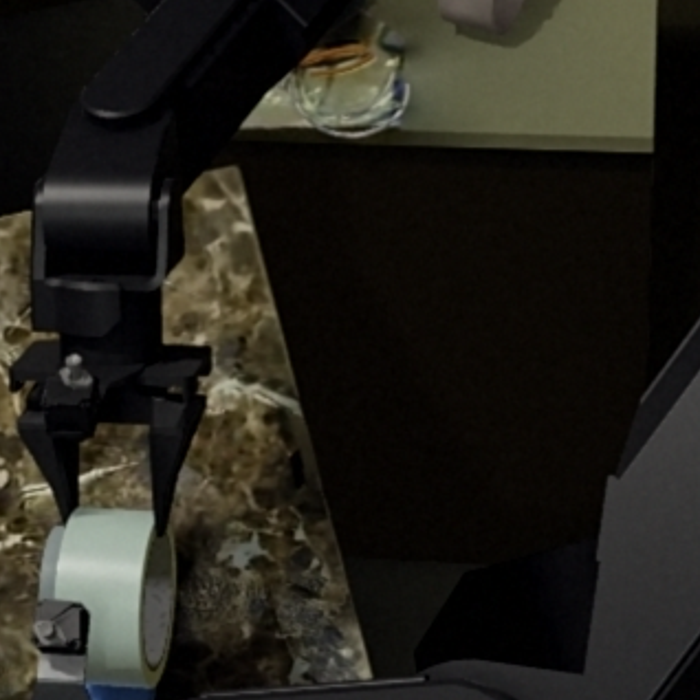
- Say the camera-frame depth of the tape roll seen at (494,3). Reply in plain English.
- 1.97 meters from the camera.
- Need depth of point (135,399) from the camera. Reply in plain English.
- I'd estimate 1.36 meters.
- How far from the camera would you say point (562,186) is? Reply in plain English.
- 1.99 meters from the camera.
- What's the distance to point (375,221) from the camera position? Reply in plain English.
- I'd estimate 2.05 meters.
